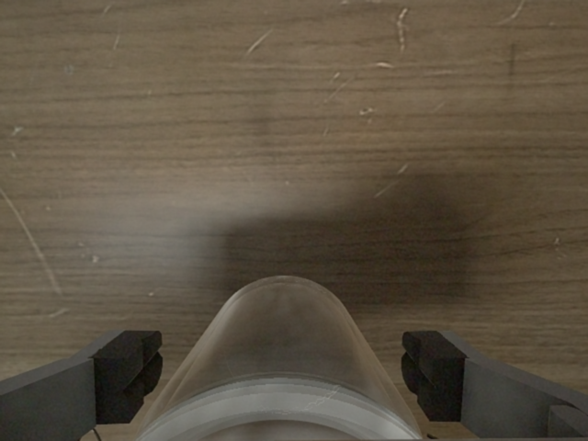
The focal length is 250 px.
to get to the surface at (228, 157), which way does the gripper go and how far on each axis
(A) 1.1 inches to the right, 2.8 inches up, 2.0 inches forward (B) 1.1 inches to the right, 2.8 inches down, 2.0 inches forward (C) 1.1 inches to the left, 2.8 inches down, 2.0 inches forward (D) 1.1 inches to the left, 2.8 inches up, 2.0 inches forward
(D) 1.1 inches to the left, 2.8 inches up, 2.0 inches forward
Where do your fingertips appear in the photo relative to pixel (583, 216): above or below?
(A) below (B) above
(A) below
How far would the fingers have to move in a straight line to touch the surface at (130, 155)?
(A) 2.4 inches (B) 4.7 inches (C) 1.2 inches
(B) 4.7 inches
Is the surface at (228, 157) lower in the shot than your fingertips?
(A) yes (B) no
(B) no
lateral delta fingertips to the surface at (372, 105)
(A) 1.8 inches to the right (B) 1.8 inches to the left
(A) 1.8 inches to the right
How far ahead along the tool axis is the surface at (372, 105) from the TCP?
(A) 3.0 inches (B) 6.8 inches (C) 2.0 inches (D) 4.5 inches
(C) 2.0 inches
